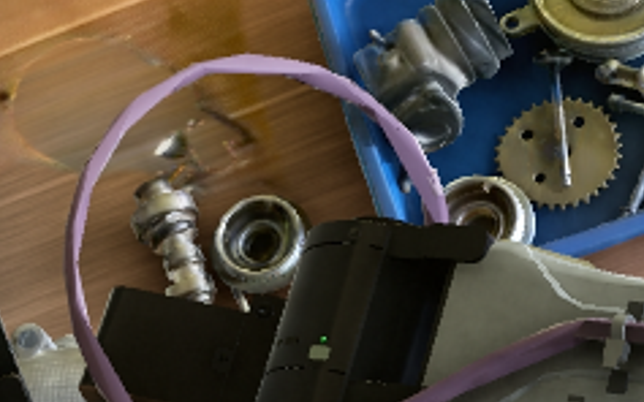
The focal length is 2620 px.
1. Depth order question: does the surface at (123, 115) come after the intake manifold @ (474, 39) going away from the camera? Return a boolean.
false
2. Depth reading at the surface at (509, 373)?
73.9 centimeters
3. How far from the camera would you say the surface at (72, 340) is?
116.2 centimeters
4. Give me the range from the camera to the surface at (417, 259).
77.1 centimeters
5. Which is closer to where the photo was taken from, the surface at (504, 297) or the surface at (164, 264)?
the surface at (504, 297)
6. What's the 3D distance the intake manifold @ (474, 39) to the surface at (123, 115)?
40.9 centimeters
